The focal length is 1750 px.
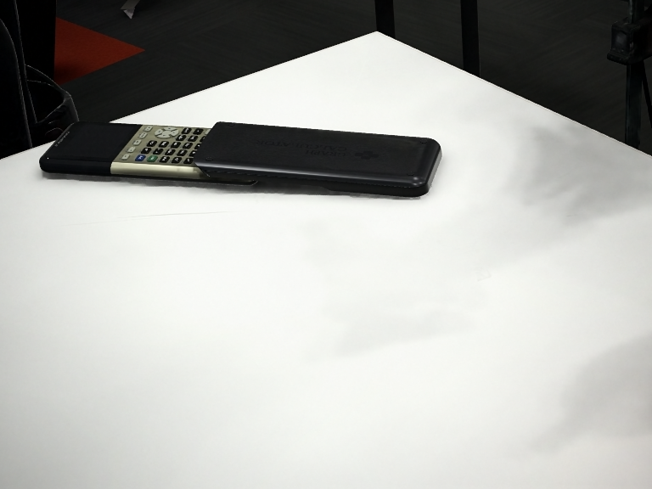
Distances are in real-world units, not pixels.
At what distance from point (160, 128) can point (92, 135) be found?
5.7 cm

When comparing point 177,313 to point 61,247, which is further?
point 61,247

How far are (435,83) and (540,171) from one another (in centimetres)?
19.9

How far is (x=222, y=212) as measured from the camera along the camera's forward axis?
4.488ft

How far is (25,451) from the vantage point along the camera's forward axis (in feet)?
3.620

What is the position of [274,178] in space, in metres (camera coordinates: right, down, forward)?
(-0.041, -0.052, 1.386)

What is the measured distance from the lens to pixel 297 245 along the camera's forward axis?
51.67 inches

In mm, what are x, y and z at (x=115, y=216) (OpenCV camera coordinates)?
(-166, -22, 1376)

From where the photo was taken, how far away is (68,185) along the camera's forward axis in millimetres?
1429

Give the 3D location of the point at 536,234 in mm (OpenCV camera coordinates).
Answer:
(157, -7, 1301)

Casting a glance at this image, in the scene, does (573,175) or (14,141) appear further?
(14,141)

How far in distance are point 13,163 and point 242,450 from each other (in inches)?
18.95

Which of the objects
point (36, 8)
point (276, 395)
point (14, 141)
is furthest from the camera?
point (36, 8)

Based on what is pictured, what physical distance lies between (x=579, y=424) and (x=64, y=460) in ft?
1.055

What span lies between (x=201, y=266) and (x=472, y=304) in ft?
0.689

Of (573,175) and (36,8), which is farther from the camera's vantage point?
(36,8)

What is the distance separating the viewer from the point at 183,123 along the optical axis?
4.982 ft

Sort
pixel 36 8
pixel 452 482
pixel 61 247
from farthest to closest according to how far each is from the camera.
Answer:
pixel 36 8 → pixel 61 247 → pixel 452 482

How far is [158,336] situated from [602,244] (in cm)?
33.2

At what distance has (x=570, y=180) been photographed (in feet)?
4.507

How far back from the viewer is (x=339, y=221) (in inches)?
52.83

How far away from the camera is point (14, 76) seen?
1.540m

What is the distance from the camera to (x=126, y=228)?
1356mm
